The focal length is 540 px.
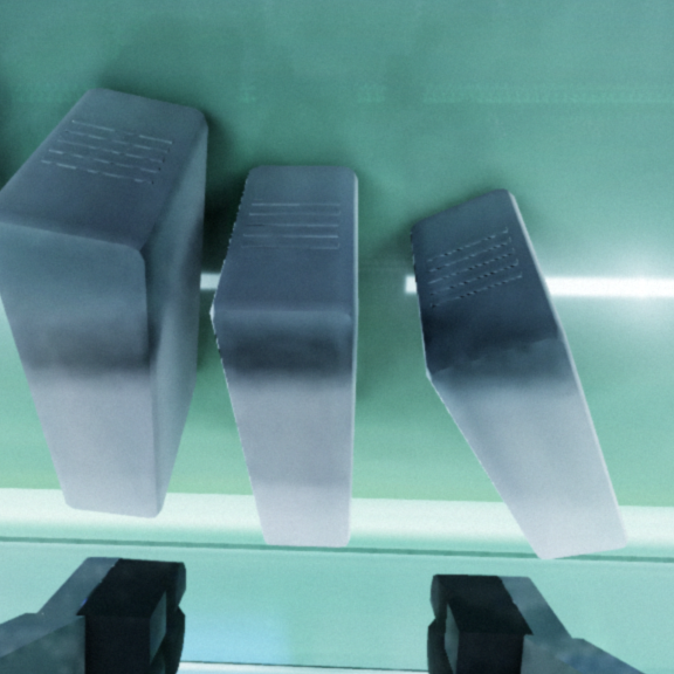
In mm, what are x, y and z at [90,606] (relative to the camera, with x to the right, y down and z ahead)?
(-32, 35, 69)

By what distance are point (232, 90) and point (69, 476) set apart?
107 millimetres

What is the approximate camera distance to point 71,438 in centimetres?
12.8

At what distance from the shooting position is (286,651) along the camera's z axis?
0.47 meters

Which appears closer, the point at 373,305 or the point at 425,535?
the point at 373,305

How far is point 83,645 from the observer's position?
6.7 centimetres

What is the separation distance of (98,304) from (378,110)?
0.252 ft

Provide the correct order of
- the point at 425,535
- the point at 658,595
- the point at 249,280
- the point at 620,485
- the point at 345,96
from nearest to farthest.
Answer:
the point at 249,280 < the point at 345,96 < the point at 620,485 < the point at 425,535 < the point at 658,595

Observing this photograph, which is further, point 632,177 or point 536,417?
point 632,177

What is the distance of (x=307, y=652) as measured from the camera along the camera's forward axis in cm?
46.5

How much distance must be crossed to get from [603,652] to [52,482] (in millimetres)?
262

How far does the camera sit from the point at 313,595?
36.1 centimetres

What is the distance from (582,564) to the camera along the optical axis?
0.31m

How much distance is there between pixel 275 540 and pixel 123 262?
109 millimetres

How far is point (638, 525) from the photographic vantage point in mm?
279

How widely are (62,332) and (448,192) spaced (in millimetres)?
98

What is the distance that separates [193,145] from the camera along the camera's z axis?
115mm

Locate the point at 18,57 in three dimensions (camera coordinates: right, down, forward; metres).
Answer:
(-0.071, -0.062, 0.119)

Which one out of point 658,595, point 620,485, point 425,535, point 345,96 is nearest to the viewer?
point 345,96

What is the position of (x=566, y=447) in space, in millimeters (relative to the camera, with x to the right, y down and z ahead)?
(53, 26, 125)

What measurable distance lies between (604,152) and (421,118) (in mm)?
46

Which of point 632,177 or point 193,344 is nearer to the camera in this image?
point 632,177

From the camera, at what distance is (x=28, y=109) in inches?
5.03
